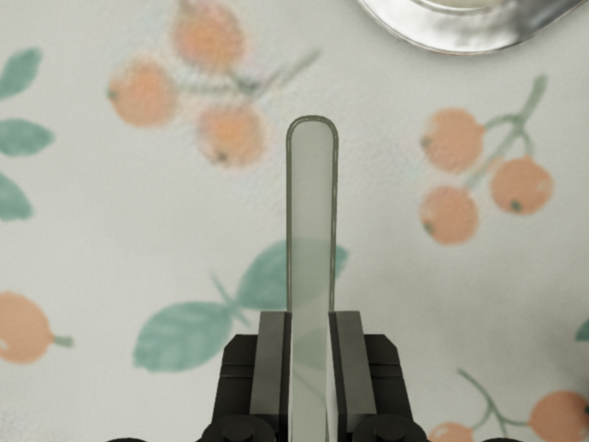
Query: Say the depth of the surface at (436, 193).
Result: Approx. 25.1 cm
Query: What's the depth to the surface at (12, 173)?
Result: Approx. 25.0 cm
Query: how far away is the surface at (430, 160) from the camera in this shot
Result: Approx. 24.9 cm
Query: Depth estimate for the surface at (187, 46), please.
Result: Approx. 24.2 cm
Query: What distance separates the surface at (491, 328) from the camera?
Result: Approx. 26.1 cm
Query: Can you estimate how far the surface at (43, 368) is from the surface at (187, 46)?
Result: Approx. 11.7 cm
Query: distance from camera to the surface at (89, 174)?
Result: Approx. 25.0 cm
